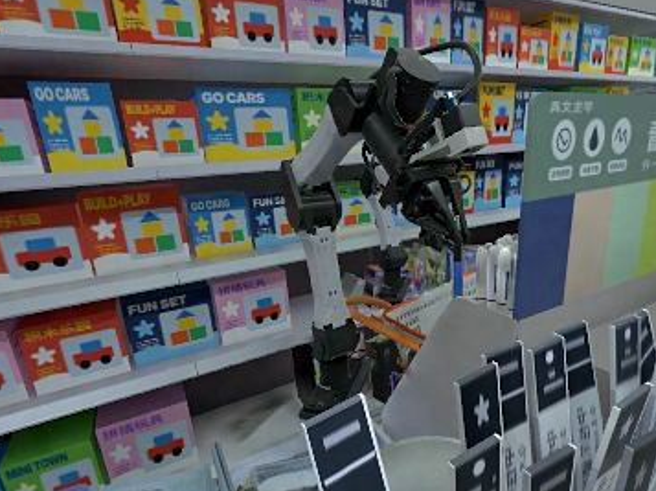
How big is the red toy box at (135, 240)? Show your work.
Real span ≈ 27.8 cm
Edges: (126, 186), (140, 270)
Span in pixels = √((140 − 126)² + (270 − 186)²) = 85 px
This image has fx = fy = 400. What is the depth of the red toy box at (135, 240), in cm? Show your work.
Depth = focal length × real span ÷ span in pixels = 400 × 27.8 ÷ 85 = 130.8 cm
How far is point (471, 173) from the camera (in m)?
1.963
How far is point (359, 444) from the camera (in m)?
0.156
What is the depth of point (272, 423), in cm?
177.0
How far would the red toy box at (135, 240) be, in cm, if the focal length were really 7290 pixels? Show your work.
Depth = focal length × real span ÷ span in pixels = 7290 × 27.8 ÷ 85 = 2384.3 cm
